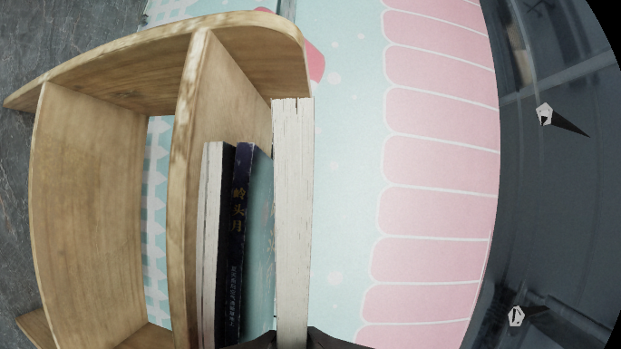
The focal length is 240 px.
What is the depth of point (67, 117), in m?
0.191
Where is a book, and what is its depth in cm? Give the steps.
Location: (299, 196)
Edges: (274, 237), (311, 237)
Size in pixels = 311 - 274 = 37 px
Physical size ≈ 1.2 cm
Depth = focal length * physical size / size in pixels = 240 * 1.2 / 37 = 7.8 cm
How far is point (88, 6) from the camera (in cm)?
28.5
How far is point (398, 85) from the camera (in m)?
0.445
